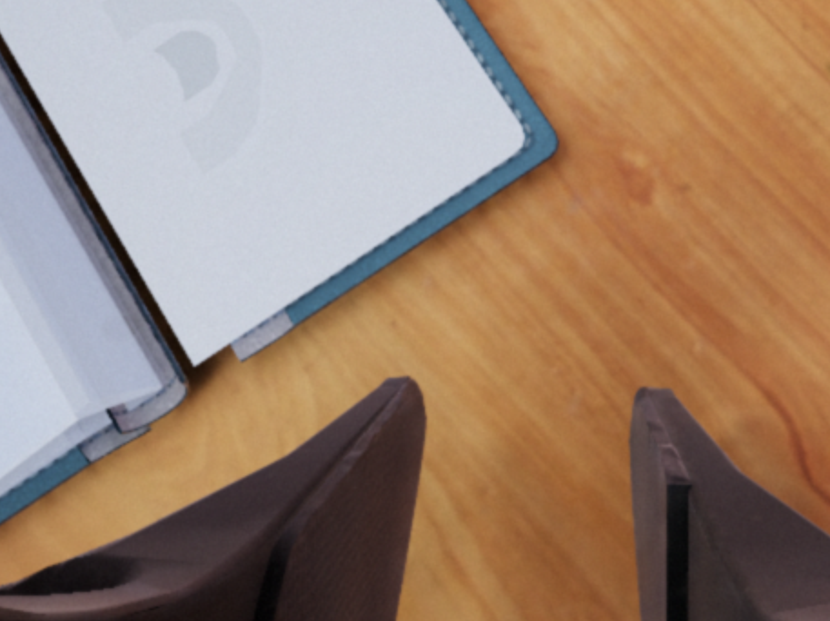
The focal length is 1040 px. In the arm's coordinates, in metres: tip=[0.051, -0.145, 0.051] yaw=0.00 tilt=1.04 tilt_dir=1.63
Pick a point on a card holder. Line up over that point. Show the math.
Card holder: pixel (258, 149)
Going straight down, the gripper lands at: (559, 389)
Gap right in the image ≈ -0.054 m
Gap up in the image ≈ 0.042 m
Image right, in the arm's axes = (cos(yaw), sin(yaw)) = (cos(0.00), sin(0.00)) = (1.000, 0.000)
Image up, in the arm's axes = (-sin(yaw), cos(yaw)) = (0.000, 1.000)
Move = gap right · image right + gap up · image up = -0.054 · (1.000, 0.000) + 0.042 · (0.000, 1.000) = (-0.054, 0.042) m
Target = tip + move = (0.051, -0.145) + (-0.054, 0.042) = (-0.003, -0.103) m
Distance to move = √((-0.054)² + 0.042²) = 0.068 m
Lined up already (within 0.02 m)? 0.068 ≥ 0.02, so no
